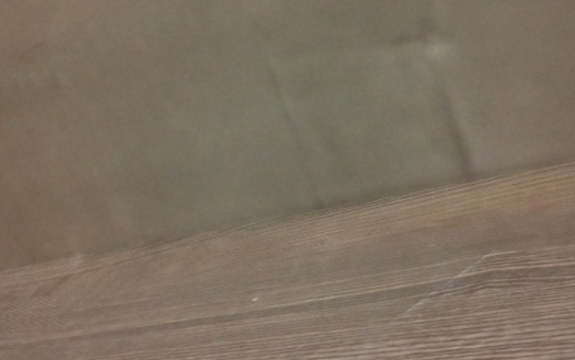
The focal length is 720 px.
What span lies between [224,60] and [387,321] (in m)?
0.287

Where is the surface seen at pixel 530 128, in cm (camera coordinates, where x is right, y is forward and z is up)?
(20.2, 59.4, 4.3)

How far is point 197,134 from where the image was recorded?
692 millimetres

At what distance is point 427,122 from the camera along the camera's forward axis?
618 mm

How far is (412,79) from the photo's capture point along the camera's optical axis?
0.604m

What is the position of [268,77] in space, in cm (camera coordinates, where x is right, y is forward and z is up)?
(-1.7, 64.2, 9.2)

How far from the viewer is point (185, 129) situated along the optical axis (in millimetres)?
694

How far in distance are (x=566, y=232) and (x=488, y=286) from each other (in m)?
0.075

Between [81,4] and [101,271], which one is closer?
[81,4]

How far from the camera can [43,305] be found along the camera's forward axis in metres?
0.723

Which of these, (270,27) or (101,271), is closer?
(270,27)

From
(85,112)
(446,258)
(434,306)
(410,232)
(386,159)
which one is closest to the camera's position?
(434,306)

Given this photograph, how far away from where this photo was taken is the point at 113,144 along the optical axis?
72.8cm

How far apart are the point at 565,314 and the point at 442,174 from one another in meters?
0.226

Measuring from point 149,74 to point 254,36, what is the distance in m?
0.116

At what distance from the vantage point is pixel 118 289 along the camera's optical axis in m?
0.694

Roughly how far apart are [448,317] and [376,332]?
1.93 inches

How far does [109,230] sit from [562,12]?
50.3 cm

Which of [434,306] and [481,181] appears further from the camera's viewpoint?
[481,181]

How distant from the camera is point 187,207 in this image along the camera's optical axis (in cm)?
73.7

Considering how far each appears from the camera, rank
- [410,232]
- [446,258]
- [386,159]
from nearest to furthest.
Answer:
[446,258], [410,232], [386,159]

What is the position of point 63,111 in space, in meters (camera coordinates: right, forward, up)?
(-0.227, 0.726, 0.070)

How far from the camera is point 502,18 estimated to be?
1.838 feet
